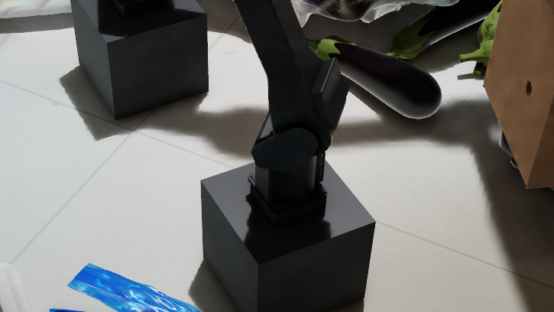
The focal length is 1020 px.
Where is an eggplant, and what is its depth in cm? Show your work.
Pixel: (379, 79)
Endpoints: (363, 87), (385, 53)
Span in pixels = √((385 − 363)² + (87 − 53)²) = 40 px
Real span ≈ 5.3 cm
Depth = focal length × real span / span in pixels = 1020 × 5.3 / 40 = 135.2 cm
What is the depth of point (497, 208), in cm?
127.4
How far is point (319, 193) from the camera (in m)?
1.074
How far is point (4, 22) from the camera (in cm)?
153.4
